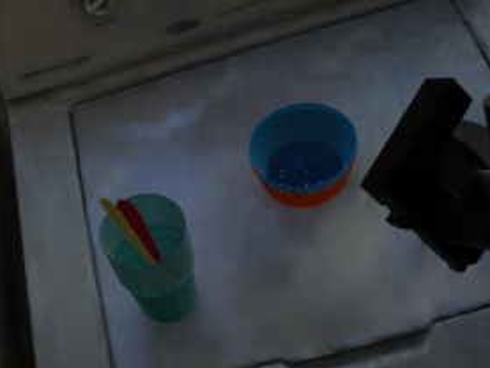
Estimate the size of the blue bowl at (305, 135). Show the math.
True span ≈ 12.1 cm
Edges: (247, 147), (356, 147)
Span in the image = 356 - 247 = 109 px
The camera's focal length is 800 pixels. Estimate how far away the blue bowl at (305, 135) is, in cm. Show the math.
Depth = focal length * true span / span in the image = 800 * 12.1 / 109 = 88.8 cm
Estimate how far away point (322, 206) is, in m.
0.915
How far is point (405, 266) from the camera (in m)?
0.853
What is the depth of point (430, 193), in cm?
59.6
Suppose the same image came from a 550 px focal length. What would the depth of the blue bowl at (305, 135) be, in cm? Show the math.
Depth = focal length * true span / span in the image = 550 * 12.1 / 109 = 61.1 cm
